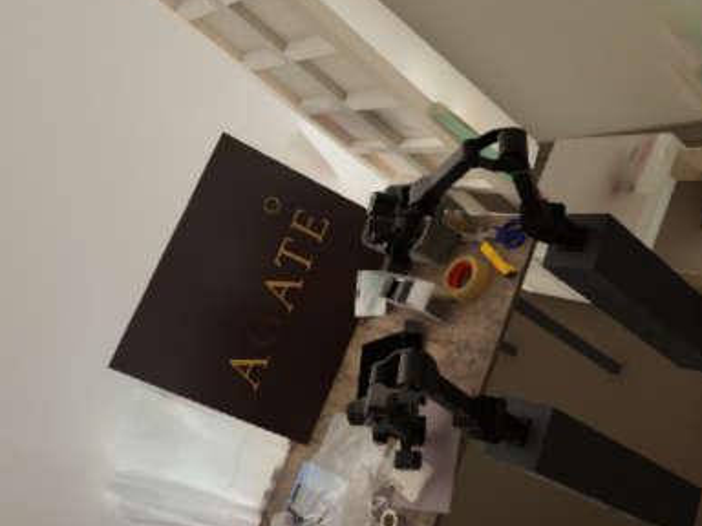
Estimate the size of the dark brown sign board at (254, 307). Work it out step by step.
True size ≈ 70.6 cm
Edge pixels: (206, 406), (316, 182)
Apparent size = √((316 - 206)² + (406 - 182)²) = 250 px
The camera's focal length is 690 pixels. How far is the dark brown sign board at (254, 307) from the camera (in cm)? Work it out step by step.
Depth = focal length × true size / apparent size = 690 × 70.6 / 250 = 194.9 cm
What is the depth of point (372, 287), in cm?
204.4
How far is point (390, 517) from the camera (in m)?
1.622
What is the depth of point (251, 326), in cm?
194.5
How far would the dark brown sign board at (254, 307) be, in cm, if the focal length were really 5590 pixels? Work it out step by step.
Depth = focal length × true size / apparent size = 5590 × 70.6 / 250 = 1578.6 cm
